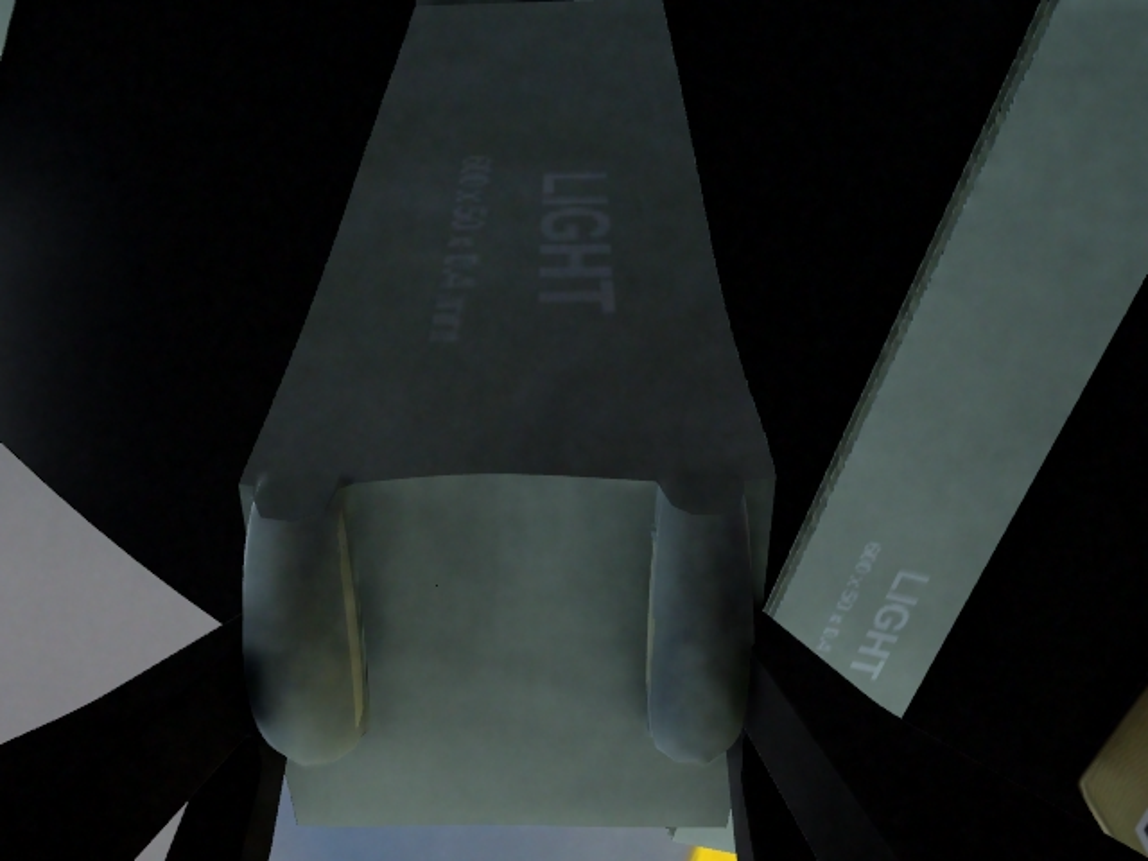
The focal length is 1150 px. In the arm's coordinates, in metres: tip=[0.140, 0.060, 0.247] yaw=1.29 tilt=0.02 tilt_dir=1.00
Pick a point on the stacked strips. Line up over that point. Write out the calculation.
Stacked strips: pixel (921, 291)
Spot straight below the gripper: (531, 207)
Error right in the image ≈ 0.095 m
Error up in the image ≈ -0.020 m
Image right, in the arm's axes = (cos(yaw), sin(yaw)) = (cos(1.29), sin(1.29)) = (0.277, 0.961)
Image up, in the arm's axes = (-sin(yaw), cos(yaw)) = (-0.961, 0.277)
Move = error right * image right + error up * image up = 0.095 * (0.277, 0.961) + (-0.020) * (-0.961, 0.277) = (0.046, 0.086) m
New position = tip + move = (0.140, 0.060) + (0.046, 0.086) = (0.186, 0.146) m
Length of the move = sqrt(0.046^2 + 0.086^2) = 0.098 m
Already lined up (within 0.02 m)? 0.098 >= 0.02, so no
